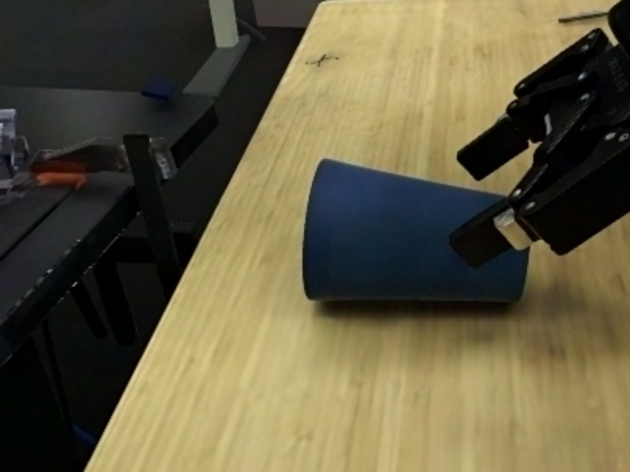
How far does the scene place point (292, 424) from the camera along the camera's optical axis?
39.4 cm

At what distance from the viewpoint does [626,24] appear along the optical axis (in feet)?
1.092

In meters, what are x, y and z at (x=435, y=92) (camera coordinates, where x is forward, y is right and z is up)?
(0.702, 0.111, 0.132)

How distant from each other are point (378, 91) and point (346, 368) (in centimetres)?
36.6

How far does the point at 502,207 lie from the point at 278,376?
156mm

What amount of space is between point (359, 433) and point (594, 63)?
0.224 m

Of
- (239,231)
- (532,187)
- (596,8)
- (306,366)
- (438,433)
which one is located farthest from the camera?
(596,8)

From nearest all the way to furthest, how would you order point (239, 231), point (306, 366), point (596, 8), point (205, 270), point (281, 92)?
1. point (306, 366)
2. point (205, 270)
3. point (239, 231)
4. point (281, 92)
5. point (596, 8)

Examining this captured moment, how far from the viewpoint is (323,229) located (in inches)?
16.48

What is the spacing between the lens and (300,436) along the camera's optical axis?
0.387 metres

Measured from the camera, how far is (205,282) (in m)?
0.504

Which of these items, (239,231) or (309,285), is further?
(239,231)

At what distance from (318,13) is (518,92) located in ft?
1.752

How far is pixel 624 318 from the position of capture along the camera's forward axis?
427 mm

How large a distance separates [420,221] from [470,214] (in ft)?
0.092

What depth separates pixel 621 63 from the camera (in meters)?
0.366

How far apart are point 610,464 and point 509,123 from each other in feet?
0.621

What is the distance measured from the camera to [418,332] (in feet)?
1.440

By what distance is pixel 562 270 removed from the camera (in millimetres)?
469

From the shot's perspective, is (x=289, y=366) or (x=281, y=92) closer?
(x=289, y=366)

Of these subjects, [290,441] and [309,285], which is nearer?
[290,441]

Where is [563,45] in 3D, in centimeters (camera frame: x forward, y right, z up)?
(75.8, 24.9, 19.0)

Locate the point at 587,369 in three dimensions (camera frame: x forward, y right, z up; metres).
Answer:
(0.399, 0.142, -0.070)
